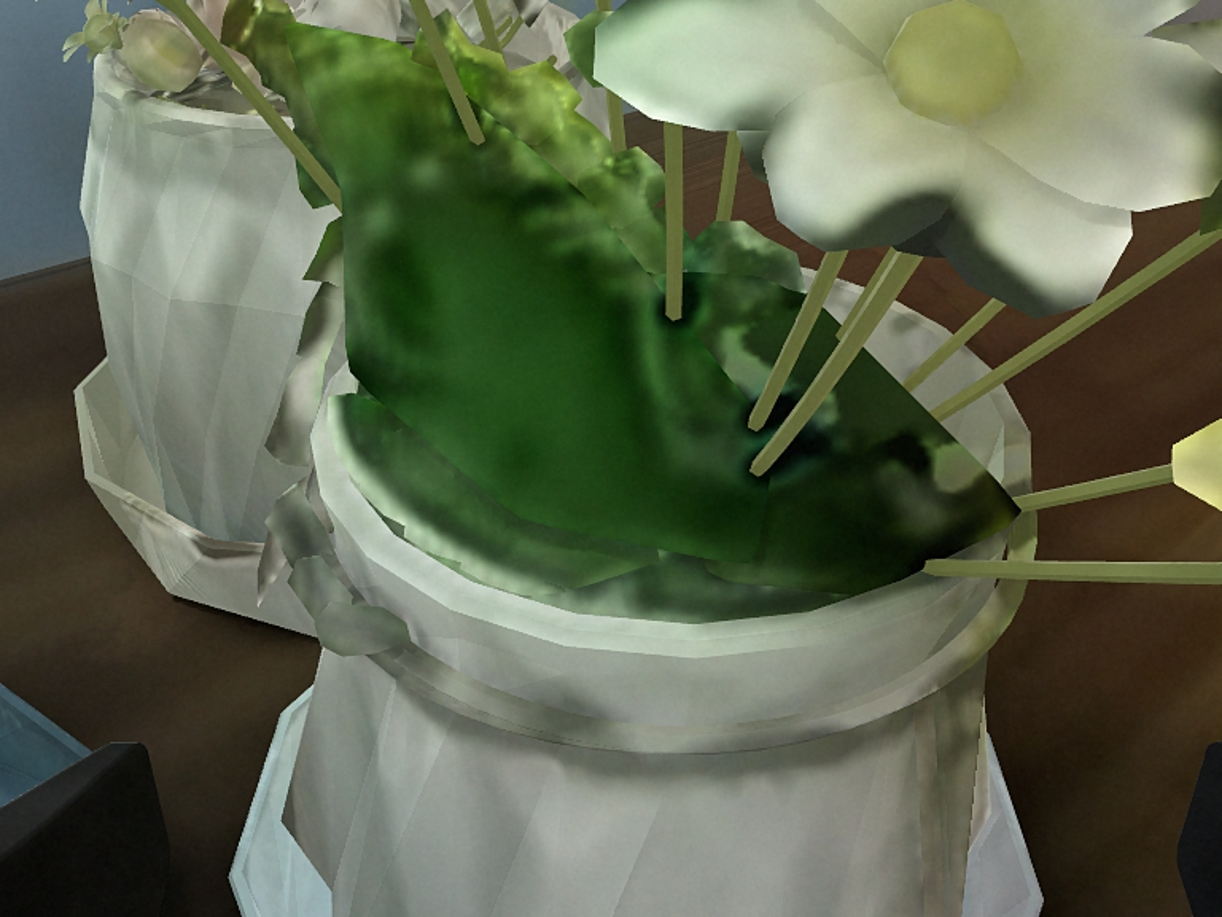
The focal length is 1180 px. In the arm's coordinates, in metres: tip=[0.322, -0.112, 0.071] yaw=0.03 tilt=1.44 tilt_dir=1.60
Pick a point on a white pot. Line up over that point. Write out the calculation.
White pot: pixel (592, 709)
Where the gripper would land: below the image
Error right in the image: about -0.008 m
Error up in the image: about 0.008 m
Image right, in the arm's axes = (cos(yaw), sin(yaw)) = (cos(0.03), sin(0.03)) = (1.000, 0.030)
Image up, in the arm's axes = (-sin(yaw), cos(yaw)) = (-0.030, 1.000)
Move = error right * image right + error up * image up = -0.008 * (1.000, 0.030) + 0.008 * (-0.030, 1.000) = (-0.008, 0.008) m
Goal = tip + move = (0.322, -0.112) + (-0.008, 0.008) = (0.314, -0.104) m
Length of the move = sqrt((-0.008)^2 + 0.008^2) = 0.011 m
Lined up before the move (within 0.02 m)? 0.011 < 0.02, so yes
